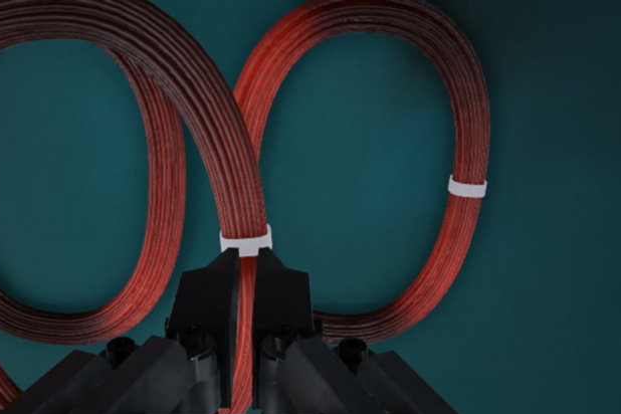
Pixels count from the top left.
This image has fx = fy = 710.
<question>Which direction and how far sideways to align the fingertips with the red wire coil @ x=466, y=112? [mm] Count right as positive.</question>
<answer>+80</answer>
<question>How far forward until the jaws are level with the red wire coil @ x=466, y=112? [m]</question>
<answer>0.077</answer>
